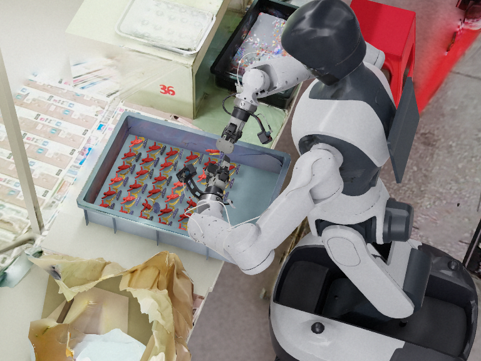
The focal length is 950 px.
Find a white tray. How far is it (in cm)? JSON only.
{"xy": [139, 19], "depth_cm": 327.3}
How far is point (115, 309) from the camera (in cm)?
292.7
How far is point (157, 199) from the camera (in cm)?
316.5
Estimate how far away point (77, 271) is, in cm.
292.1
